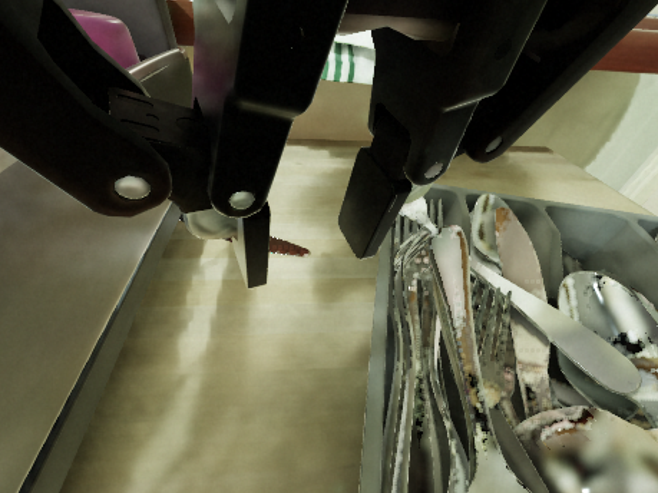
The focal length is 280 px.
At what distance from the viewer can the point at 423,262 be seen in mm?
216

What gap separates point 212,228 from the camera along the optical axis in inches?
2.67

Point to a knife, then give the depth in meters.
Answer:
(531, 367), 0.144 meters

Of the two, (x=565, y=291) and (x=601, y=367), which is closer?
(x=601, y=367)

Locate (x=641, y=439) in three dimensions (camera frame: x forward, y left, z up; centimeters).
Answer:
(11.1, -12.1, -7.6)

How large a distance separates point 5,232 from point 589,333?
0.237 meters

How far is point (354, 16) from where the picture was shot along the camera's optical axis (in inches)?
1.74

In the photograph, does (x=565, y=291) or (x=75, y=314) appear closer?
(x=75, y=314)

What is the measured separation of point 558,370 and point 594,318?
3.6 cm

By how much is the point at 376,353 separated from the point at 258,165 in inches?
3.92

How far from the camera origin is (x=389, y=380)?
0.157 meters

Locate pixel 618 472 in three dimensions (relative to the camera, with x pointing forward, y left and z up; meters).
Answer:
(0.100, -0.101, -0.080)

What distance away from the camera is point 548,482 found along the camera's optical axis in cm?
10.5

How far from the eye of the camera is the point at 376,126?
0.284ft

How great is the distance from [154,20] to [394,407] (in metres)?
0.263

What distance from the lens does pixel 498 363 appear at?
6.02 inches

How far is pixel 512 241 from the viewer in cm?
20.3

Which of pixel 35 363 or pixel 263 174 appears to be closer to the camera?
pixel 263 174
